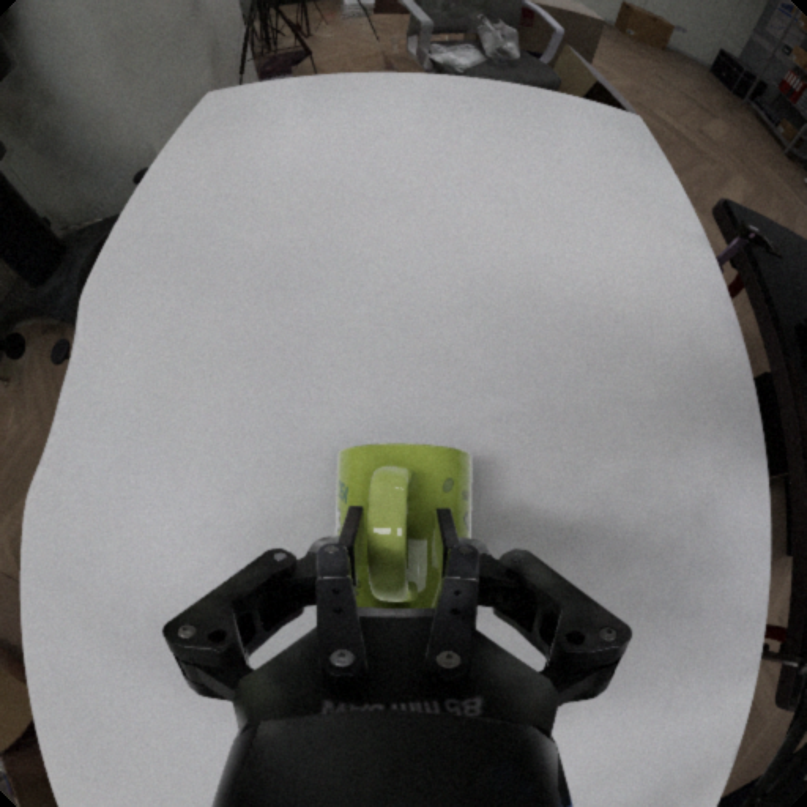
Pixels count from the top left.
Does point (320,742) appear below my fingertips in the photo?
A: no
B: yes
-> B
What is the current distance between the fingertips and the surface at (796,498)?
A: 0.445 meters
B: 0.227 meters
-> A
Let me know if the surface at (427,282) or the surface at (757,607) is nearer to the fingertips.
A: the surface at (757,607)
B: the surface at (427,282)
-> B
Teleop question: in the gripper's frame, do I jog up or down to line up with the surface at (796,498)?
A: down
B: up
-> A
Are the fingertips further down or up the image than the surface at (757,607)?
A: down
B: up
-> B
